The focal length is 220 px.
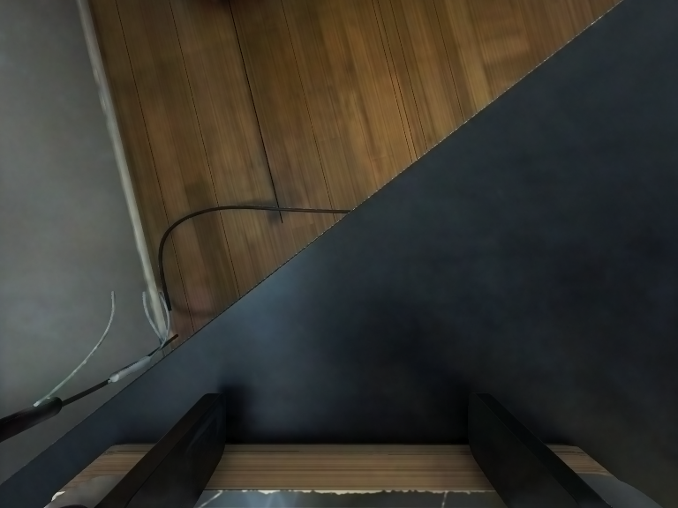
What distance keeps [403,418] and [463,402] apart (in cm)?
2.3

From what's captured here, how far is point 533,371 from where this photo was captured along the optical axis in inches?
3.26

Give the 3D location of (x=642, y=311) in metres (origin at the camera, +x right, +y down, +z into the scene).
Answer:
(0.115, 0.022, 0.083)

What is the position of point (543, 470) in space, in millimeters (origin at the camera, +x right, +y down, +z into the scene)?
(46, 48, 49)

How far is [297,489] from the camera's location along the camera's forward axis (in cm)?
6.6

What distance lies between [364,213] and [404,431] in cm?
8.3

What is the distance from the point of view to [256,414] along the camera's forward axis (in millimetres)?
82

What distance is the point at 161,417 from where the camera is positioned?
0.082 metres

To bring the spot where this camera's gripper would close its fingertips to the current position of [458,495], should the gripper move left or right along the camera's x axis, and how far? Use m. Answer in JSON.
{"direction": "right", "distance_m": 0.033}

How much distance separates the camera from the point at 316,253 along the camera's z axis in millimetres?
83

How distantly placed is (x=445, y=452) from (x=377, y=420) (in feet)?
0.083

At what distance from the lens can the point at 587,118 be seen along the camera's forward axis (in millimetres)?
84

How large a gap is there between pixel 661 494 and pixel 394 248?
13.6 cm

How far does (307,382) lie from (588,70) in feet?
0.523

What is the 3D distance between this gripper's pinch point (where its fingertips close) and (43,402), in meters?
0.465

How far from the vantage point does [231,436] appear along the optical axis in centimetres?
8.2

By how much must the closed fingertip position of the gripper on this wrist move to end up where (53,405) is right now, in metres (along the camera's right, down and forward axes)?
(-0.388, 0.145, 0.205)

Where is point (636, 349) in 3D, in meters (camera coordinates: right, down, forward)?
(0.112, 0.036, 0.083)

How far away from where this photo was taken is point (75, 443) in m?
0.082

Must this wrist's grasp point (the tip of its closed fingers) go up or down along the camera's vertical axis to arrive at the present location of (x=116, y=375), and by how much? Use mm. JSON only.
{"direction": "down", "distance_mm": 146}

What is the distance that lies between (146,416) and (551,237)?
0.546 feet

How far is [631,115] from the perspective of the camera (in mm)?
84
